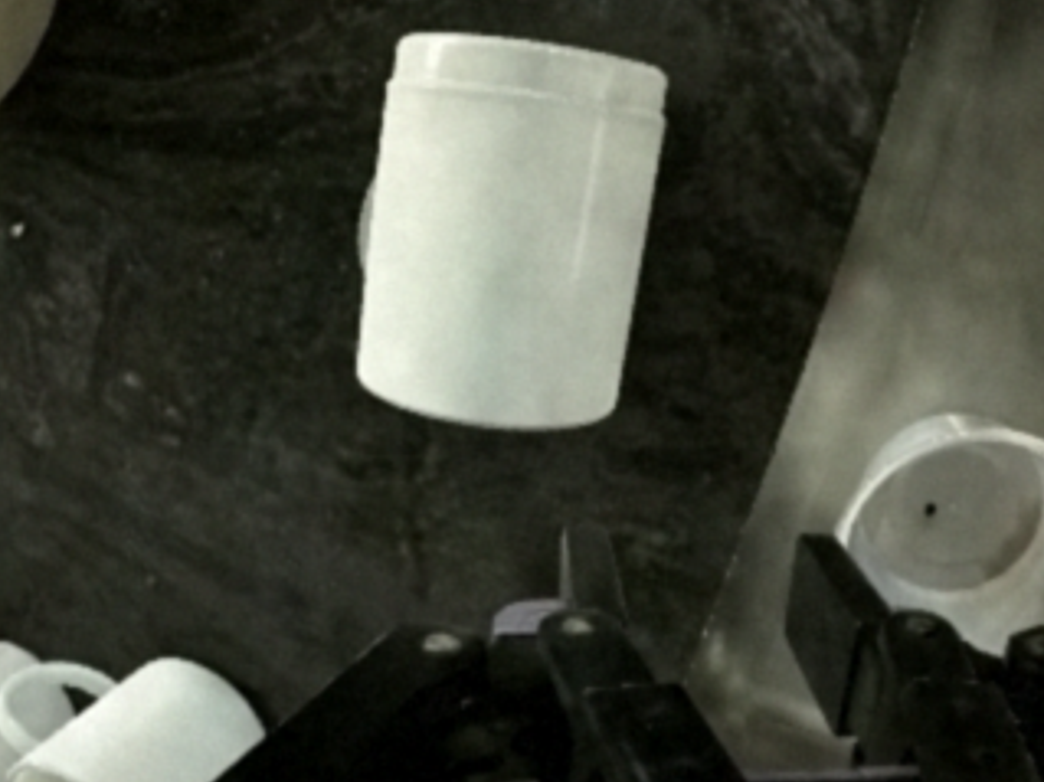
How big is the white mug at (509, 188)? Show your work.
True size ≈ 8.7 cm
Opposite edges: (468, 424), (535, 42)
Size in pixels = sqrt((535 - 468)^2 + (424 - 42)^2) = 388 px
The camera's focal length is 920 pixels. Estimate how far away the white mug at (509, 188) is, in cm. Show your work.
Distance from the camera = focal length * true size / size in pixels = 920 * 8.7 / 388 = 20.6 cm
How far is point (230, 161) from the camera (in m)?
0.278
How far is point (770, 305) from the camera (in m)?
0.249
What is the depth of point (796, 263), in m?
0.243
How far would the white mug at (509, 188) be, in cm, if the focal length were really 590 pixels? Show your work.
Distance from the camera = focal length * true size / size in pixels = 590 * 8.7 / 388 = 13.2 cm
